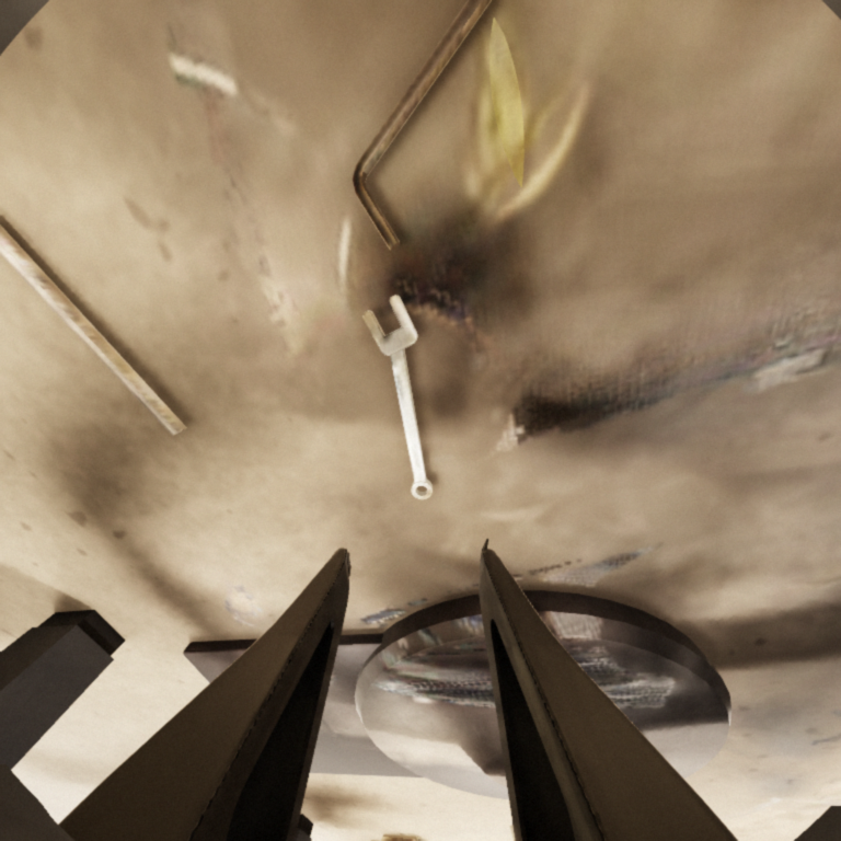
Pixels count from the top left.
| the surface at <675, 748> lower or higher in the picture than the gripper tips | lower |
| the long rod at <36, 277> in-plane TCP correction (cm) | 17.6 left, 9.1 up |
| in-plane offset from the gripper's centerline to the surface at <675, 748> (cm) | 19.8 right, 23.2 down |
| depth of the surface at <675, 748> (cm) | 20.8 |
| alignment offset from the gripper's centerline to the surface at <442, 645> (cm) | 1.6 right, 13.0 down |
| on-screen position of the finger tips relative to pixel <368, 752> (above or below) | above |
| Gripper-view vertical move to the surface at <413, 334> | up |
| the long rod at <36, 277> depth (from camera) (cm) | 12.3 |
